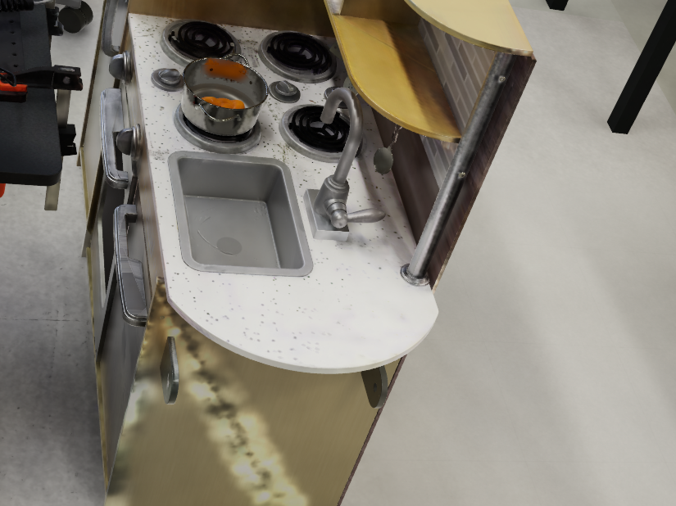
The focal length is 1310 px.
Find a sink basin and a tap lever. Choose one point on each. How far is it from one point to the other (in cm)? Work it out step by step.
Sink basin: pixel (260, 193), depth ≈ 201.7 cm
Tap lever: pixel (335, 210), depth ≈ 187.6 cm
Offset across the image ≈ 12.3 cm
Depth offset = 201.7 - 187.6 = 14.1 cm
Distance = sqrt(offset across the image^2 + depth offset^2) = sqrt(12.3^2 + 14.1^2) = 18.7 cm
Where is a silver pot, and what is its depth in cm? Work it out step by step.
Pixel: (221, 70)
Edges: (182, 94), (267, 94)
Apparent size = 267 - 182 = 85 px
Real size ≈ 12.9 cm
Depth = focal length * real size / apparent size = 1310 * 12.9 / 85 = 198.8 cm
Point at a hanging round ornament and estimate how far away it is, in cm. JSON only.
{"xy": [384, 163], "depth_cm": 194.8}
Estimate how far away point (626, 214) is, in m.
3.153
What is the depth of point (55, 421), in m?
2.243
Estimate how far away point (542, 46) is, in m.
3.624
